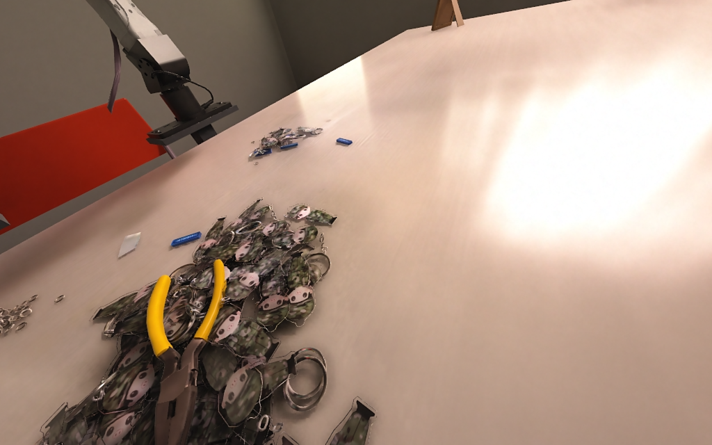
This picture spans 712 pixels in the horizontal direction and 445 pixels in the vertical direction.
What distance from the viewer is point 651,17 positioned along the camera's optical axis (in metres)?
0.536

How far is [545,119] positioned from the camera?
0.912ft

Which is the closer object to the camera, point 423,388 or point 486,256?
point 423,388

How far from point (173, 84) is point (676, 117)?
81.8 centimetres

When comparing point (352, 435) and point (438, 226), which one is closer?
point (352, 435)

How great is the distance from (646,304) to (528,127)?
0.771ft

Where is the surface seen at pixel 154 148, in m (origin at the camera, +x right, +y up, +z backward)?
(-0.640, 0.235, -0.668)

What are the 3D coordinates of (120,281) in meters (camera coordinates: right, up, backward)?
(-0.230, -0.058, -0.206)

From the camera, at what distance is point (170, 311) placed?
0.147 metres

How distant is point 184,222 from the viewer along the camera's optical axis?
0.849 ft

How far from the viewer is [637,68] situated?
1.111 ft

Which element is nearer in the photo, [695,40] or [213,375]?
[213,375]

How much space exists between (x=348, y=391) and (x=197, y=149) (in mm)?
520

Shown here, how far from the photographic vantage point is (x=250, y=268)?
0.563ft

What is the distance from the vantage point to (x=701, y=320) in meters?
0.111

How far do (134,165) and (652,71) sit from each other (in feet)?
3.851

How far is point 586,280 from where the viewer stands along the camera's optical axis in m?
0.134
